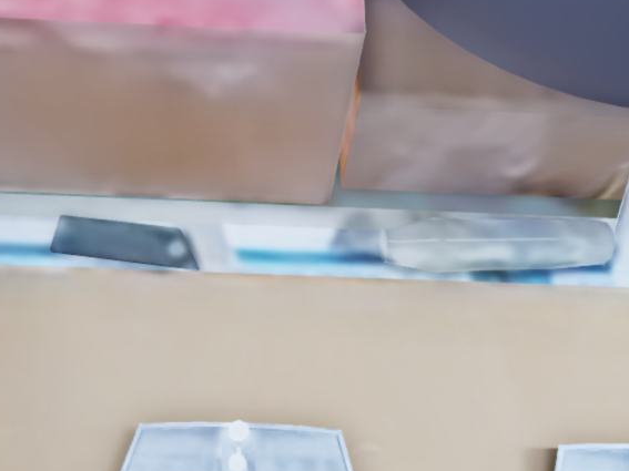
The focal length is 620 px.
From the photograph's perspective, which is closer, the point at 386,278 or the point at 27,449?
the point at 27,449

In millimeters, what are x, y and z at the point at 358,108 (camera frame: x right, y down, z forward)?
(15, -44, 214)

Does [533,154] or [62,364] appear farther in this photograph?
[533,154]

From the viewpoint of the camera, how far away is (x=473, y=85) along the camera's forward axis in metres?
0.219

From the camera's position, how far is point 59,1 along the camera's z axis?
0.167 metres

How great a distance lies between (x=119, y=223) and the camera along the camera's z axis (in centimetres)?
23.3

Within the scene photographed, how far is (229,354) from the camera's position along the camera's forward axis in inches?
8.34

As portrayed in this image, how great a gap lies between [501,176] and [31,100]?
0.176 meters

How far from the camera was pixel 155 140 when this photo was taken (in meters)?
0.214

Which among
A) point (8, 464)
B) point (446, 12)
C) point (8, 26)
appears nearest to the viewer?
point (8, 26)

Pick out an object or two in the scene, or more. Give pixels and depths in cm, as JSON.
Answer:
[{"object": "dark grey slab", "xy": [166, 238], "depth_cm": 23.2}]

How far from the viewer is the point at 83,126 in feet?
0.678

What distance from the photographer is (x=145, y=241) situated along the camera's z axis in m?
0.230

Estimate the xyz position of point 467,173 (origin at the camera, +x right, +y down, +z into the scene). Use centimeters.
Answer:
(6.0, -2.5, 24.9)

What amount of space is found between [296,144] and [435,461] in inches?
4.53

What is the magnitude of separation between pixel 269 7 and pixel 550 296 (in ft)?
0.475

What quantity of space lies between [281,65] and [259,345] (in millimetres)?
95

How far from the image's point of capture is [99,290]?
218 millimetres
